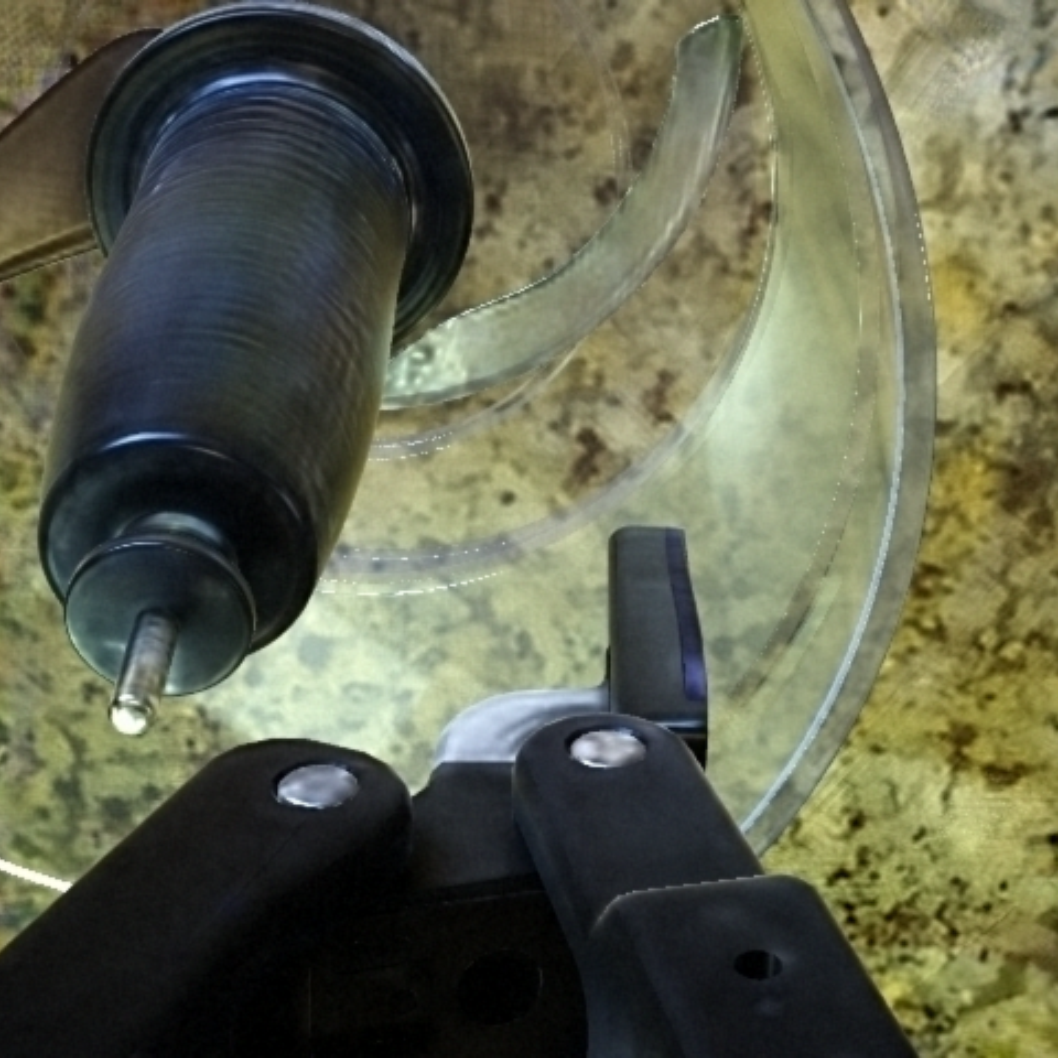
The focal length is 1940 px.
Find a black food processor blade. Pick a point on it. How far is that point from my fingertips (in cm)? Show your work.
Where the fingertips would meet: pixel (920, 629), depth ≈ 17.3 cm
Black food processor blade: pixel (162, 514), depth ≈ 22.8 cm
Forward = object depth − fingertip depth = 22.8 − 17.3 = 5.5 cm
Right of the fingertips ≈ -8.0 cm
Down from the fingertips ≈ -1.1 cm
Total distance = √(forward² + right² + down²) = √(5.5² + (-8.0)² + (-1.1)²) = 9.8 cm
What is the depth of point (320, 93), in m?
0.31
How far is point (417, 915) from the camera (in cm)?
12.0
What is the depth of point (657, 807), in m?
0.12
